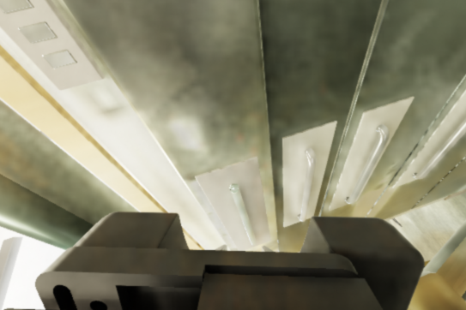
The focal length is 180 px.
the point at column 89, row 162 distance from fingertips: 13.4 centimetres
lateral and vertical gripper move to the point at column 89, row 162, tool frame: 11.5 centimetres to the left, 6.8 centimetres up
